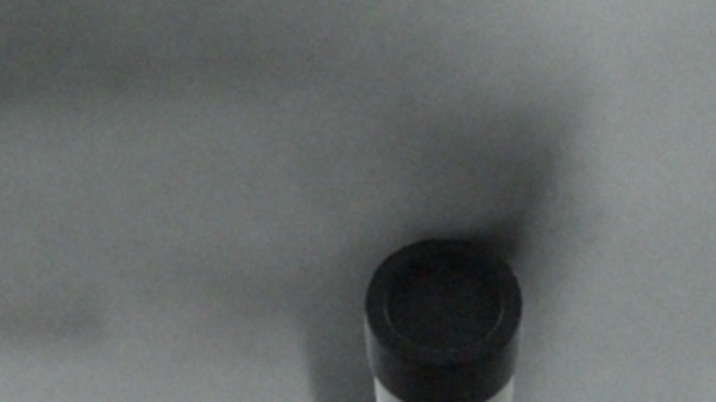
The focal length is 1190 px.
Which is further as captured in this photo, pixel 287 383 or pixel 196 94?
pixel 287 383

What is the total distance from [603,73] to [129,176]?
3.8cm

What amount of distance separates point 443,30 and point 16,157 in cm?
3.6

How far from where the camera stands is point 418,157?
3.66 inches

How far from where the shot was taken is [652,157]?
0.092 metres

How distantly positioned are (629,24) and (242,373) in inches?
2.15

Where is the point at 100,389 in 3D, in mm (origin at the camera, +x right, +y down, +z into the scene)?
(-26, 19, 120)

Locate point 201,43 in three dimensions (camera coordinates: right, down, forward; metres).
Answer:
(-0.011, -0.011, 0.085)

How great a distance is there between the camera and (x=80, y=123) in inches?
3.61

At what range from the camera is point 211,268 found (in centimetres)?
10.5

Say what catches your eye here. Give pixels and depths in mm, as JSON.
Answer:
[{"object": "white marker", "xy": [459, 356], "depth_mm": 92}]

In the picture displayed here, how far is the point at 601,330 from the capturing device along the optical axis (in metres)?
0.110

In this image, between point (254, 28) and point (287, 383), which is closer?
point (254, 28)

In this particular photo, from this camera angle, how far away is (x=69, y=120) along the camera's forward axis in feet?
0.300

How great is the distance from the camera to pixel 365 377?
117mm

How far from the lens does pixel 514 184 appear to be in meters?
0.095

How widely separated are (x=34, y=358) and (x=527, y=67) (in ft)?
0.192
